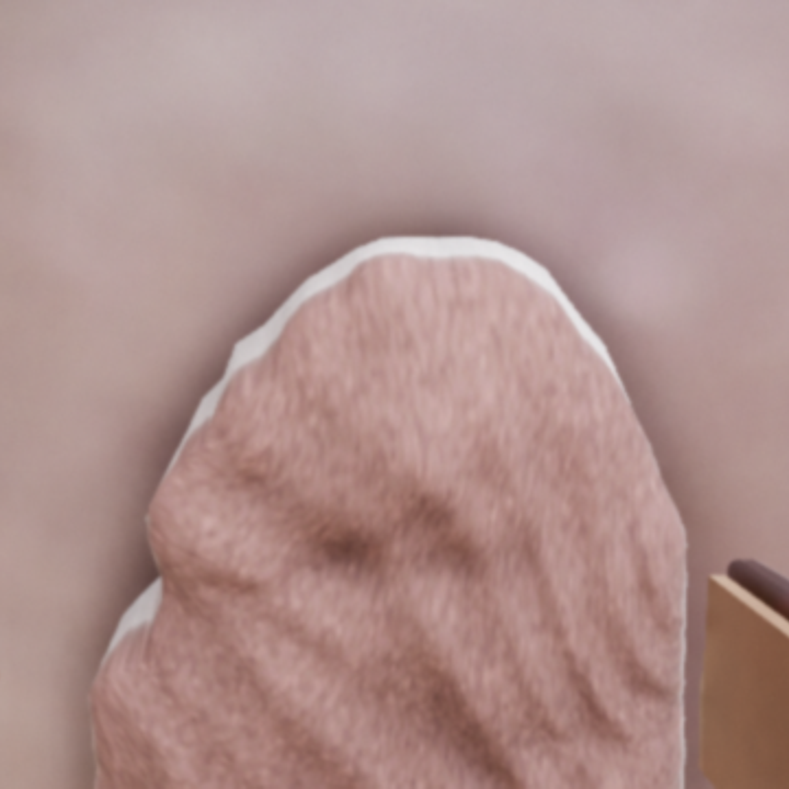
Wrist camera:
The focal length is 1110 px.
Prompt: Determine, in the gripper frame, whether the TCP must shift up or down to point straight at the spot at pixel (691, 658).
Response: down

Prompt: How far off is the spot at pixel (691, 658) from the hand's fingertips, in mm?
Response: about 94 millimetres

